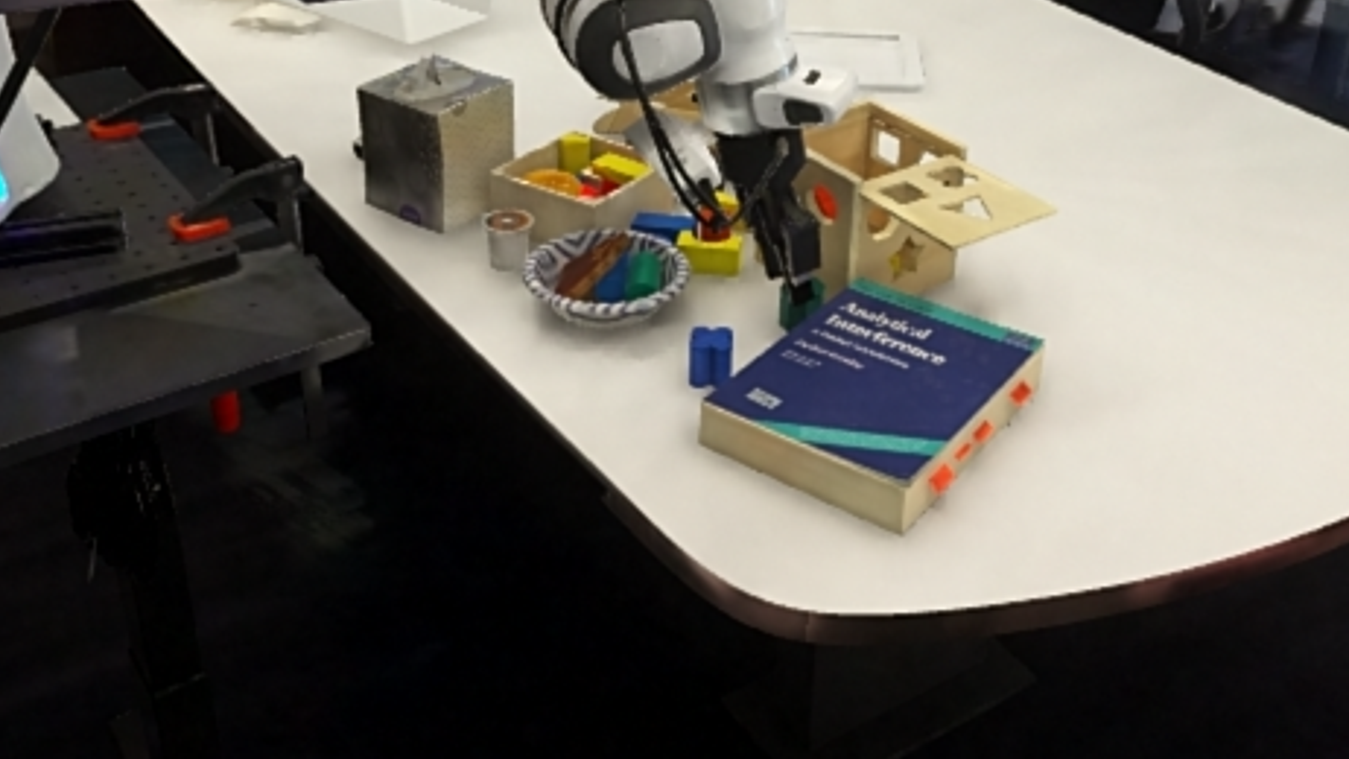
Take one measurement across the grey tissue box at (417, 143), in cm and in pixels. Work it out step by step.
Real size ≈ 15.0 cm
Edge pixels: (362, 143), (513, 143)
Size in pixels = 513 - 362 = 151 px
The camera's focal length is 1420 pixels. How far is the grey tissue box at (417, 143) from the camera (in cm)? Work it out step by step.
Depth = focal length · real size / size in pixels = 1420 · 15.0 / 151 = 141.1 cm
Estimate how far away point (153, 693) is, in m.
1.315
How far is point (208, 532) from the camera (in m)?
2.126
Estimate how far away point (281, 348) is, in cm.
95.8
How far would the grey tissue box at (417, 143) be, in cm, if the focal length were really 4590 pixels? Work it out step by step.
Depth = focal length · real size / size in pixels = 4590 · 15.0 / 151 = 456.0 cm
